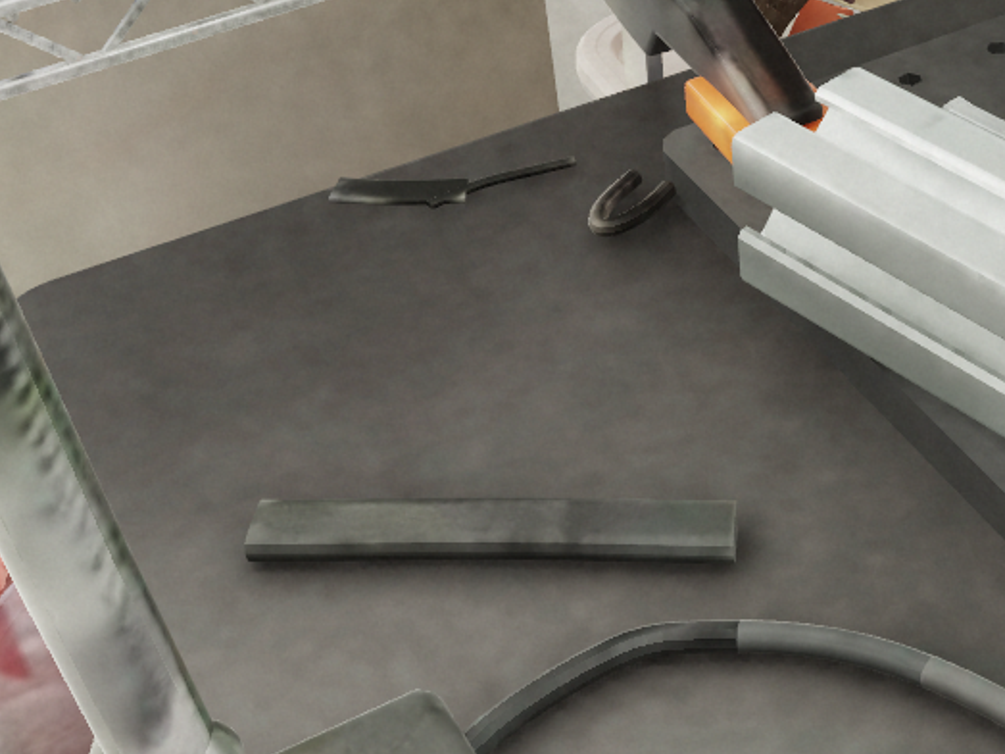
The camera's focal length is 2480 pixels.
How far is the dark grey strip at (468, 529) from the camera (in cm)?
48.6
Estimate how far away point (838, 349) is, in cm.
52.1
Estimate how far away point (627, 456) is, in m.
0.504
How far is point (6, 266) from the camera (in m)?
1.679
